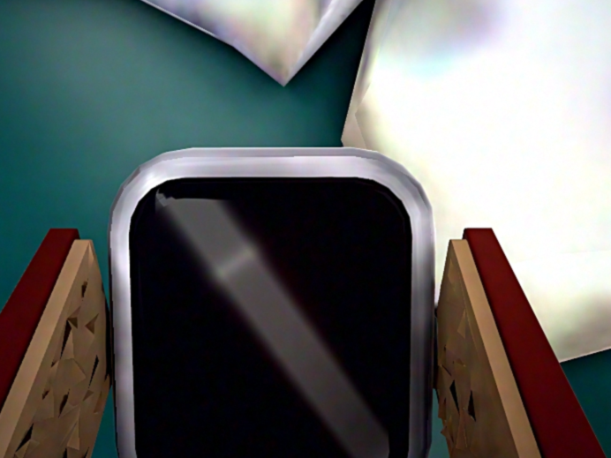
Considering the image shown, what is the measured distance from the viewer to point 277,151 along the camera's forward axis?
0.09m

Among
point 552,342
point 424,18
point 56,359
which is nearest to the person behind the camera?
point 56,359

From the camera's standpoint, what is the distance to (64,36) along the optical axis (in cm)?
13.8

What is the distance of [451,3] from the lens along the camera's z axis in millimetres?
115

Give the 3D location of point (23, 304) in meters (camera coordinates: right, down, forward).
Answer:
(-0.031, 0.008, 0.072)

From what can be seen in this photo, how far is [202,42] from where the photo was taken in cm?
13.9

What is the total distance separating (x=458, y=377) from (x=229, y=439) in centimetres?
3.1

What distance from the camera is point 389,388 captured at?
0.09 m

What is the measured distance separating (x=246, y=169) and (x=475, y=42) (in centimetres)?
5.5

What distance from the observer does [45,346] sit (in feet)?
0.22

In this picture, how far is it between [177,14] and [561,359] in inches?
4.19

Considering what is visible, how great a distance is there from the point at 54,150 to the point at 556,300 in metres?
0.11

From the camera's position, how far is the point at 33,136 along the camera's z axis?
0.462ft

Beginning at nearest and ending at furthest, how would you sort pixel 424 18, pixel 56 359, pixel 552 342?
1. pixel 56 359
2. pixel 424 18
3. pixel 552 342

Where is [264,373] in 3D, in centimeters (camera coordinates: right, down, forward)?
(-0.5, 1.9, 8.6)

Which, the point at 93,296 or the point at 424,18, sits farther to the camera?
the point at 424,18

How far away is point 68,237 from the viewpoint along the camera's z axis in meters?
0.08

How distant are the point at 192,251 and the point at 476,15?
0.217ft

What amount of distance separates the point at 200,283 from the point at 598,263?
0.09 metres

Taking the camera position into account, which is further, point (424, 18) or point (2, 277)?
point (2, 277)

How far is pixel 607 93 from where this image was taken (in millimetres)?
118

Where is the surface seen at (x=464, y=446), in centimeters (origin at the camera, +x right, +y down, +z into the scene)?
(1.8, 2.5, 7.6)

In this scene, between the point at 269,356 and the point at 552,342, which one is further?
the point at 552,342
